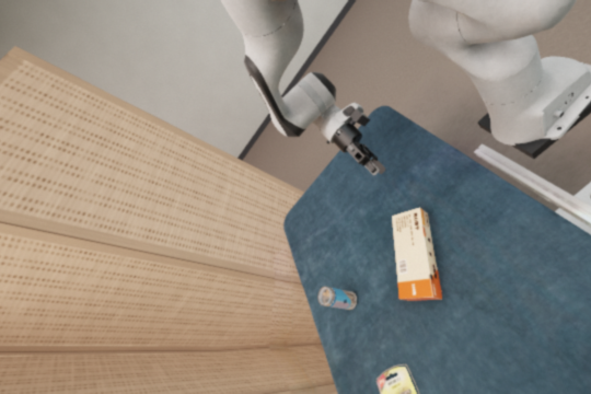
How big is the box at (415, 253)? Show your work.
Physical size: about 22.9 cm
Opposite edges: (412, 209), (420, 299)
Size in the image = sqrt((420 - 412)^2 + (299 - 209)^2) = 90 px
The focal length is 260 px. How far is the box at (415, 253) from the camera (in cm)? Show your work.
Depth = focal length * physical size / size in the image = 260 * 22.9 / 90 = 66.2 cm
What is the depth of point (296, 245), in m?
1.09
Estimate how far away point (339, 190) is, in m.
1.03
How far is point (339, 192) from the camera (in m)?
1.03
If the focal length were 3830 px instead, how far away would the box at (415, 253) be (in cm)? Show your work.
Depth = focal length * physical size / size in the image = 3830 * 22.9 / 90 = 974.5 cm
